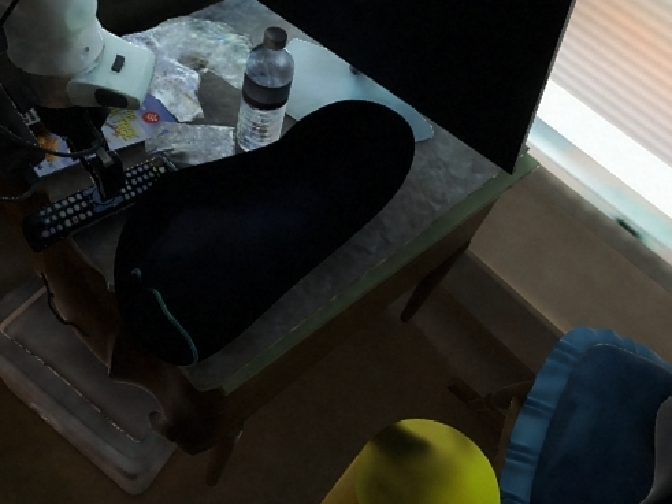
Teleop here, how wide is the dark bolster at (234, 228) so I can set the jaws? Use mm. Just the number. 162
Identify whichever of the water bottle at (263, 93) and the dark bolster at (234, 228) lies farther from the camera. water bottle
